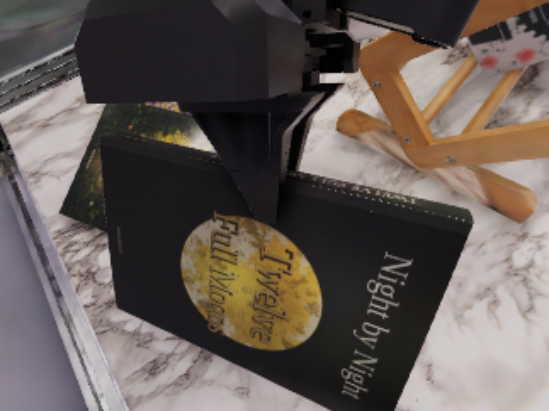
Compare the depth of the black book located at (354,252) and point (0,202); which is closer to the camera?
The black book located at (354,252) is nearer the lens.

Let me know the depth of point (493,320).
Approximately 31.3 centimeters.

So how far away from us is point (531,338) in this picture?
Somewhere near 30.6 centimeters.

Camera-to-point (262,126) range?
15.0 centimeters or so.

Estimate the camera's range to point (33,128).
43.7 centimeters or so.

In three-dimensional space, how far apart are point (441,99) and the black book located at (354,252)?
That's roughly 29.7 centimeters.

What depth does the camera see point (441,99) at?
Estimated at 39.3 centimeters.

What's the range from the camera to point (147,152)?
Somewhere near 19.5 centimeters.

